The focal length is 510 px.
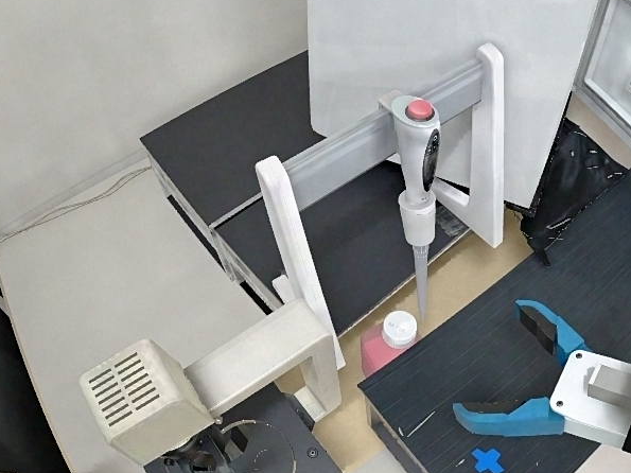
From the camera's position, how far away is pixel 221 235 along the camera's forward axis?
2.373 feet

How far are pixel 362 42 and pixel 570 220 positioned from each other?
39.9cm

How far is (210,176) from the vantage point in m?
0.790

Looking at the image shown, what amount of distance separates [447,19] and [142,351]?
0.437 meters

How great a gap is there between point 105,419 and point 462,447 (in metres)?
0.397

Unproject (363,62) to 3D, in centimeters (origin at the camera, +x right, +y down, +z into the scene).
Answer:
(5.7, -21.6, 60.3)

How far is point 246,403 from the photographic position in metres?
0.554

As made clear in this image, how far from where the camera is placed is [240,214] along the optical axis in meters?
0.744

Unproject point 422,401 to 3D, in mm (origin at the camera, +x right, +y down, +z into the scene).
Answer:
(120, 194, 562)

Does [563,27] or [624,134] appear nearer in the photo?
[563,27]

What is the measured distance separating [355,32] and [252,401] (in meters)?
0.447

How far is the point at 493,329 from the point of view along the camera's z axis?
0.604 metres

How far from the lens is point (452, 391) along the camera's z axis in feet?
1.853

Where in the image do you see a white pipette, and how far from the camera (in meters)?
[417, 219], 0.503 meters

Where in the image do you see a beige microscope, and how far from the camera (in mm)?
(192, 401), 319 mm

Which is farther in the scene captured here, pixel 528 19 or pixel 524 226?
pixel 524 226

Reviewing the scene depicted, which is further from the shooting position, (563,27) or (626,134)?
(626,134)

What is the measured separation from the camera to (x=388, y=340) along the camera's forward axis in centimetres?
59.4

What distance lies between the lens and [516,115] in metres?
0.540
